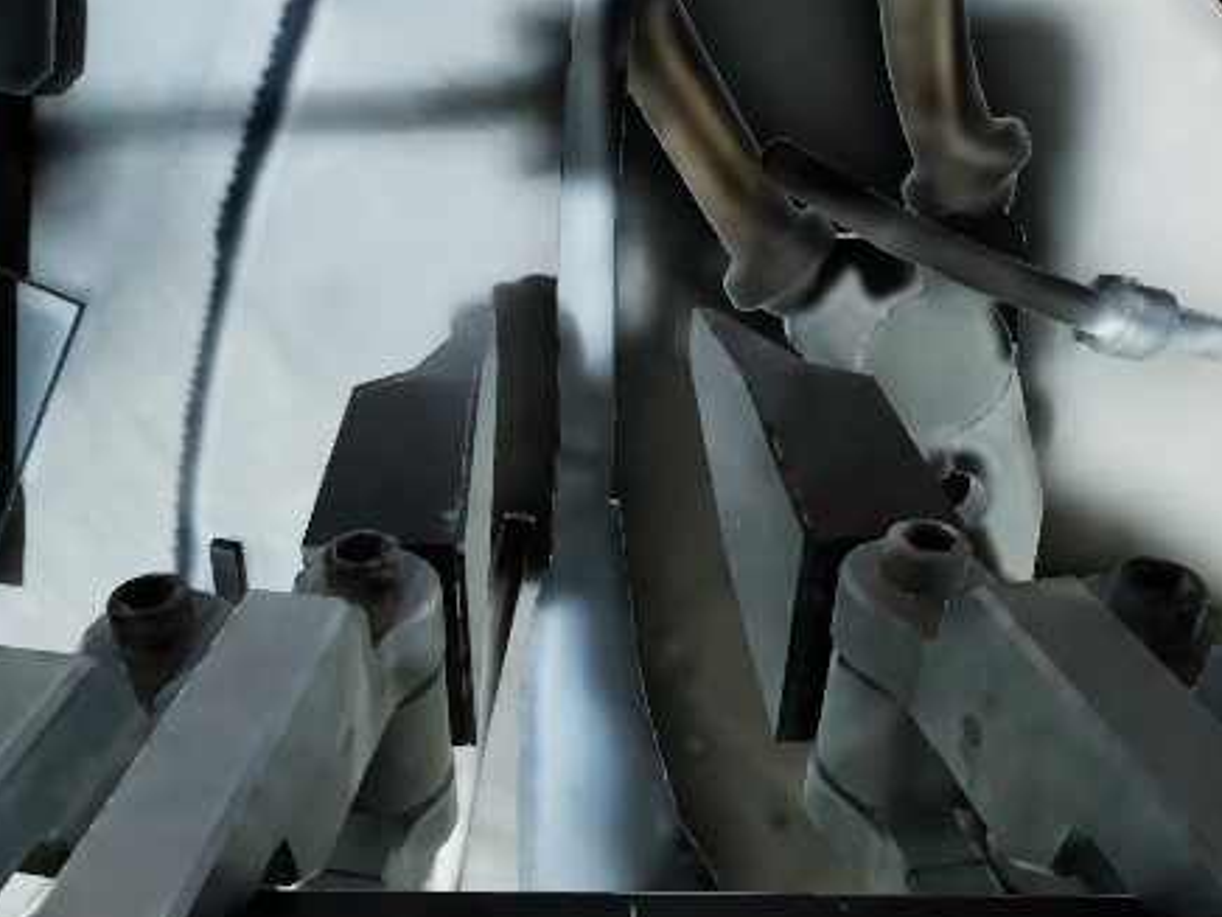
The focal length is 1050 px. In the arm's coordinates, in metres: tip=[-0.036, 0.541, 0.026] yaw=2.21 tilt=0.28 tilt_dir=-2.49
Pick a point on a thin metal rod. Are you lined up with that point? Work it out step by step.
Thin metal rod: pixel (811, 180)
Where the gripper would land: (587, 313)
Gap right in the picture ≈ 0.028 m
Gap up in the picture ≈ 0.018 m
Picture right, in the arm's axes = (cos(yaw), sin(yaw)) = (cos(2.21), sin(2.21)) = (-0.597, 0.803)
Picture up, in the arm's axes = (-sin(yaw), cos(yaw)) = (-0.803, -0.597)
Move = gap right × picture right + gap up × picture up = 0.028 × (-0.597, 0.803) + 0.018 × (-0.803, -0.597) = (-0.031, 0.012) m
New position = tip + move = (-0.036, 0.541) + (-0.031, 0.012) = (-0.067, 0.553) m
Distance to move = √((-0.031)² + 0.012²) = 0.033 m
Lined up (within 0.02 m)? 0.033 ≥ 0.02, so no
